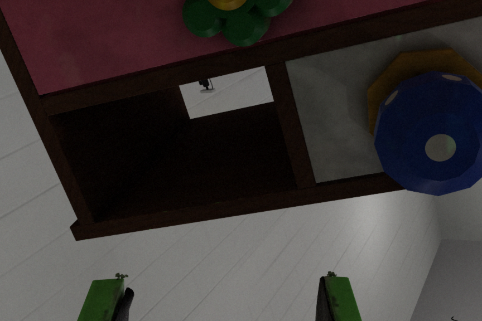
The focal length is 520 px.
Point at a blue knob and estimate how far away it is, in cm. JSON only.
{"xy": [427, 135], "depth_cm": 15.6}
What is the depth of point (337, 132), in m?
0.202
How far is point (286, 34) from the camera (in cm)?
20.0
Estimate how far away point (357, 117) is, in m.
0.199
